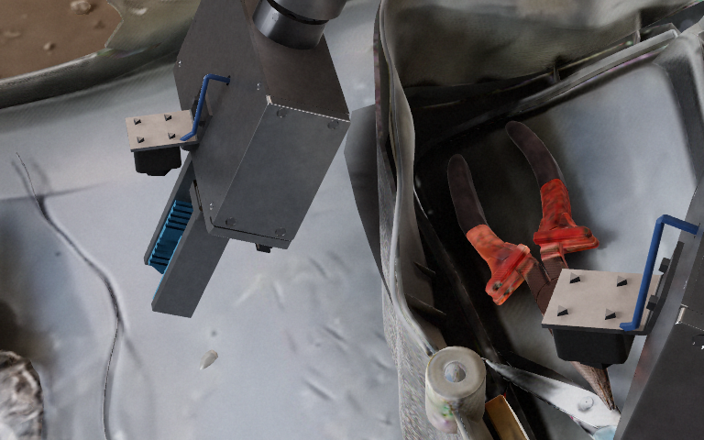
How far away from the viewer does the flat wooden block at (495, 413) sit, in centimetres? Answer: 91.7 cm
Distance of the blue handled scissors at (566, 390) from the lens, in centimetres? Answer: 92.1 cm
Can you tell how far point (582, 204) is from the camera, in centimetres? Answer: 99.5 cm
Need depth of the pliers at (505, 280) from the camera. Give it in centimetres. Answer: 97.5 cm
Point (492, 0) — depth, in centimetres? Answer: 104.8 cm
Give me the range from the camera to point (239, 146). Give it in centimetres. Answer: 91.8 cm
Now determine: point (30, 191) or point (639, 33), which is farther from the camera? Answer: Point (30, 191)
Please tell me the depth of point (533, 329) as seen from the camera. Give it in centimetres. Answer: 96.9 cm
